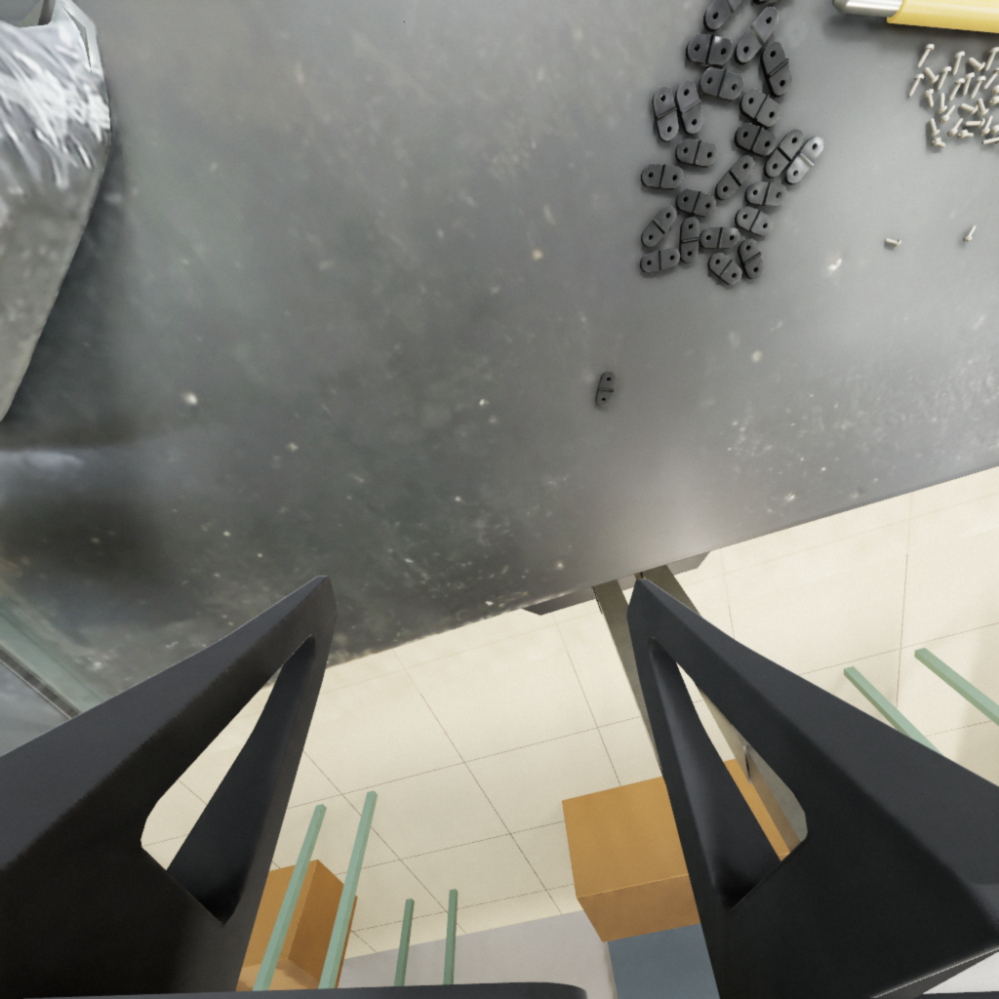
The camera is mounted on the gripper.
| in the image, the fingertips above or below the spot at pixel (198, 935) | above |
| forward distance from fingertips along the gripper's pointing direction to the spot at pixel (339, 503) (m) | 0.176 |
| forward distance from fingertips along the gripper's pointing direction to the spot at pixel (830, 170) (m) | 0.200 |
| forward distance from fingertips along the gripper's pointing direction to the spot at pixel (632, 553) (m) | 0.170 |
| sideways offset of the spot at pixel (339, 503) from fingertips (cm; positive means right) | -10.8 |
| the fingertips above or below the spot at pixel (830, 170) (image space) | below |
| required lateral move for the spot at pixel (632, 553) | right |
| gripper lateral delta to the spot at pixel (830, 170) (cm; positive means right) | +19.0 |
